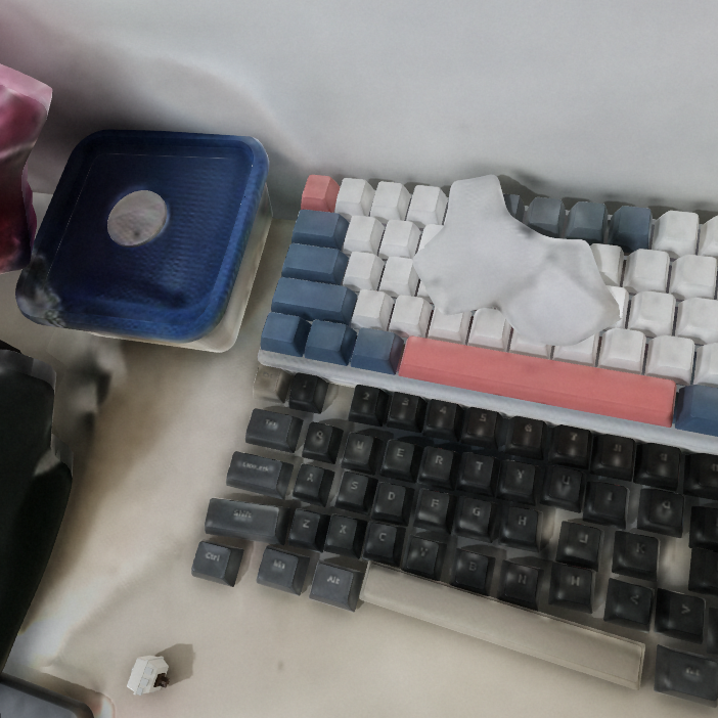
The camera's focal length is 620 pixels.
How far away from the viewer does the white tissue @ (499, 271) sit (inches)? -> 11.2in
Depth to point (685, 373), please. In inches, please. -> 10.3in
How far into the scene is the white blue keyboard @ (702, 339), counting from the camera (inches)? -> 10.6in
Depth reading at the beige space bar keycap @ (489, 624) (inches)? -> 10.3in
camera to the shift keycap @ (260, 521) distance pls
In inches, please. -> 11.6in
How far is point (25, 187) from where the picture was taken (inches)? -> 10.6in
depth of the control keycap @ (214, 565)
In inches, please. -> 11.5in
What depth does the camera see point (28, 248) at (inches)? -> 10.9in
